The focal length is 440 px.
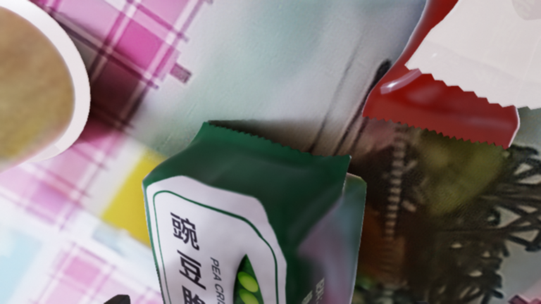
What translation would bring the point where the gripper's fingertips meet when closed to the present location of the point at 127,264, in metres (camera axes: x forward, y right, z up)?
(0.026, -0.044, 0.007)

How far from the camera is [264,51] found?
0.352ft

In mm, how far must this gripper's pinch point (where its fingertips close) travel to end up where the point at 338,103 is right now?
56

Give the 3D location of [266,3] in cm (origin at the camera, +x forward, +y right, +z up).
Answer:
(10.3, -0.1, 3.5)

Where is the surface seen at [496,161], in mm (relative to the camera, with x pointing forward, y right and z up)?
(117, 61, -3)

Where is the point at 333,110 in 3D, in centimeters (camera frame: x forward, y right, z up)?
(11.2, 1.6, 1.1)

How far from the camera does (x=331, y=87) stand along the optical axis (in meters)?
0.11

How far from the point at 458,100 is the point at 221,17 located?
0.188 ft

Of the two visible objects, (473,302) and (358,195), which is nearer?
(358,195)

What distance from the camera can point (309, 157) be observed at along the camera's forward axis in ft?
0.31

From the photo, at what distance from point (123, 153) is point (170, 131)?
0.049 feet

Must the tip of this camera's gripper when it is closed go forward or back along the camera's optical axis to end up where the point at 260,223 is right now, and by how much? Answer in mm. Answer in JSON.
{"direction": "back", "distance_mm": 28}

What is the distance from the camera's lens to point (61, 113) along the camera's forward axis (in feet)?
0.34

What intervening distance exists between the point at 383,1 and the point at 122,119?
0.07 metres

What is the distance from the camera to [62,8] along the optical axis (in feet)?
0.34

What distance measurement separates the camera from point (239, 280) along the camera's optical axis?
0.286 ft

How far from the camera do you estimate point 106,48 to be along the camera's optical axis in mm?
107

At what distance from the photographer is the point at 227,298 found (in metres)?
0.09

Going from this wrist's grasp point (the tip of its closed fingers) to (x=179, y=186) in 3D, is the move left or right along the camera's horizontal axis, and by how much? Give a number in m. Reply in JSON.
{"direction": "left", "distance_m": 0.020}

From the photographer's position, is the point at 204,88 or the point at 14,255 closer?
the point at 204,88

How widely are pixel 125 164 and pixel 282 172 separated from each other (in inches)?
2.01

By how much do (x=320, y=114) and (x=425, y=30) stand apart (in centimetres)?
3.3

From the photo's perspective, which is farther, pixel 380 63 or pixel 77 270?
pixel 77 270

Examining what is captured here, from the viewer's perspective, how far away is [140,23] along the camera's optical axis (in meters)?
0.10
